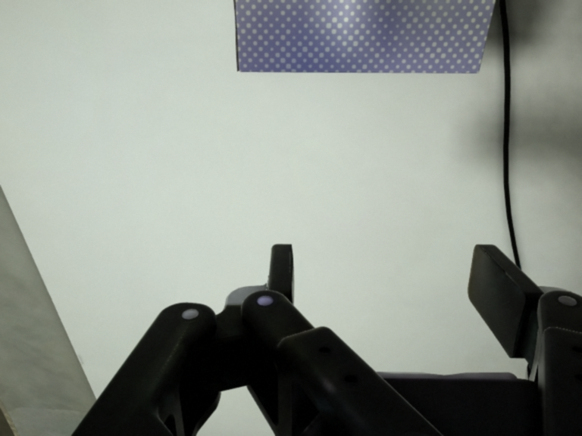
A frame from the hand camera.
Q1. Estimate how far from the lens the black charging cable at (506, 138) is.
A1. Close to 0.358 metres.

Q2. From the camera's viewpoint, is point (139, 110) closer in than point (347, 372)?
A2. no

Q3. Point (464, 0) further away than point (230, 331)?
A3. yes

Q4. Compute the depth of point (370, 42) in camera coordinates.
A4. 0.201 metres.

